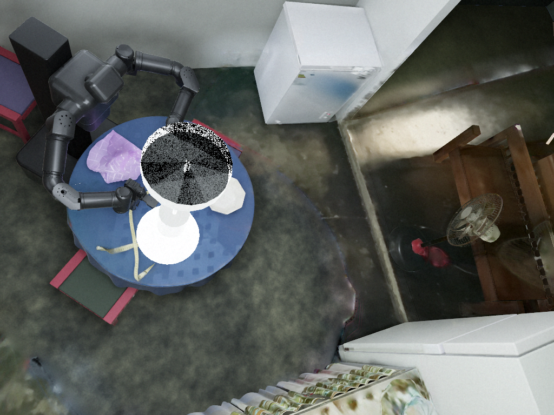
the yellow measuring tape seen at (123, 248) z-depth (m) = 2.12
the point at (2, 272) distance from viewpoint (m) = 2.56
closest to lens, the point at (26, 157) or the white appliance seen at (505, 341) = white appliance seen at (505, 341)
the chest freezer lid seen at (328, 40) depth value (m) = 2.90
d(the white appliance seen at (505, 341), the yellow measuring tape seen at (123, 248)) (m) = 1.84
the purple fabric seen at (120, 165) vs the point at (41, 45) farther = purple fabric seen at (120, 165)
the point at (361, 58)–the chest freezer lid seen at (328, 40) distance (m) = 0.28
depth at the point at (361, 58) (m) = 2.96
